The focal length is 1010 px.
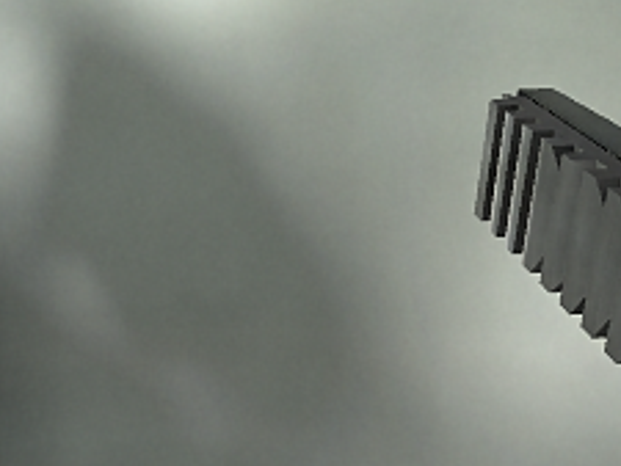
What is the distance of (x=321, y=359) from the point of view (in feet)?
0.642

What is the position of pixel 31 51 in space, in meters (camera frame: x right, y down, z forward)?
(-0.056, -0.037, 0.199)

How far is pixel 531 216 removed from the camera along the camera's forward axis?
9.4cm

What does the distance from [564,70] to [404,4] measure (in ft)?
0.083

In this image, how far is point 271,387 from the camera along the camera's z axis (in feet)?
0.673

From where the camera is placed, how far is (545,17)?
0.146 m

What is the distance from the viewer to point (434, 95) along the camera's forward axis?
160 mm

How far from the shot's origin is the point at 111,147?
0.200 metres

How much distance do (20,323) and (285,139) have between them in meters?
0.096

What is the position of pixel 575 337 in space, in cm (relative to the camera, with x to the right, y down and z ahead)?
(4.0, 1.7, 16.5)

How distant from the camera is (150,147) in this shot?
0.196m

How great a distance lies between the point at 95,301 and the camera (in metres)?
0.222

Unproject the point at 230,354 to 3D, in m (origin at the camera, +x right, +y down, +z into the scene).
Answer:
(-0.017, 0.025, 0.208)

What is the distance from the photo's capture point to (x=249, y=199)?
0.189m
